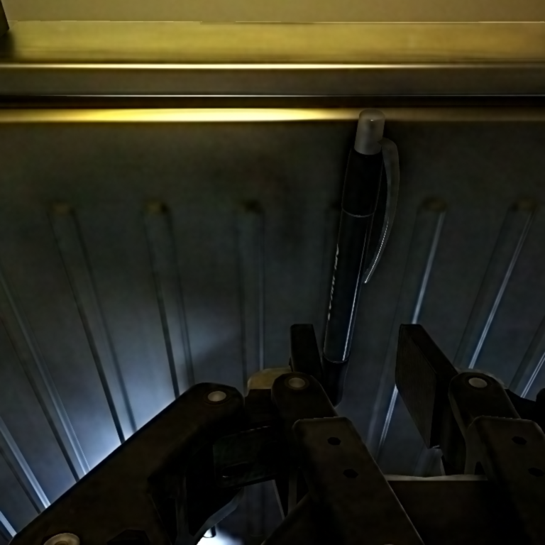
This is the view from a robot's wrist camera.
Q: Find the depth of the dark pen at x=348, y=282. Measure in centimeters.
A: 17.7 cm or so.
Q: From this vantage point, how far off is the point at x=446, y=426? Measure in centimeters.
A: It's roughly 13.4 cm from the lens.
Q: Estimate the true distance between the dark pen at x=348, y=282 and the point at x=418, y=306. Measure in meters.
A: Approximately 0.036 m.
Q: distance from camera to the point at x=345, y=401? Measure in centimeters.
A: Roughly 23.6 cm from the viewpoint.
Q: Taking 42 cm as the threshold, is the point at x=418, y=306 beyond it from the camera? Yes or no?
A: No
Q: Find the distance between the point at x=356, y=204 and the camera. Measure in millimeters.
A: Its depth is about 157 mm.
